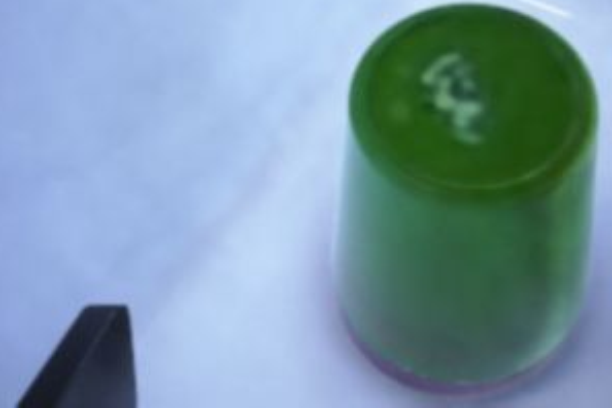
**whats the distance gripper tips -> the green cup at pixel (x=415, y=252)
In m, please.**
0.050

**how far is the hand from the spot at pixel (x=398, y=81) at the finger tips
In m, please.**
0.066

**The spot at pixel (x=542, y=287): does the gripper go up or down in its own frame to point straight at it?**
down

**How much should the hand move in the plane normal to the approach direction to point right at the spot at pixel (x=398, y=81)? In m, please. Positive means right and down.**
[0.001, -0.028]

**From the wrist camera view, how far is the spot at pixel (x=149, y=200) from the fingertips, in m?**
0.144

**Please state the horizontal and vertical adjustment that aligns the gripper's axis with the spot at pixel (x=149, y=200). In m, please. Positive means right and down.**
[-0.076, 0.025]

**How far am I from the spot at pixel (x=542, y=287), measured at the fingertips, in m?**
0.075

